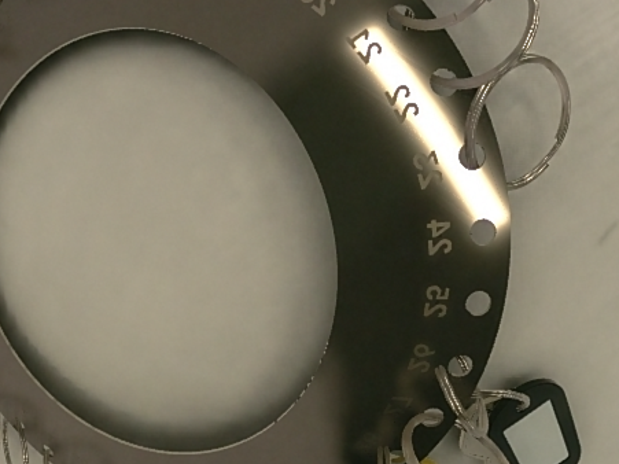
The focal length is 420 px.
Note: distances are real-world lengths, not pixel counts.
distance between the point at (452, 121) and the point at (280, 405) = 7.0 centimetres
depth of the point at (280, 405) = 9.0 centimetres
measured depth of the point at (452, 121) = 5.6 centimetres
estimated 3D distance, the point at (282, 206) to the point at (500, 107) = 4.6 centimetres
the point at (526, 393) observed depth = 7.8 centimetres
the point at (282, 206) depth = 7.8 centimetres
range the point at (382, 240) to the point at (526, 393) = 5.3 centimetres
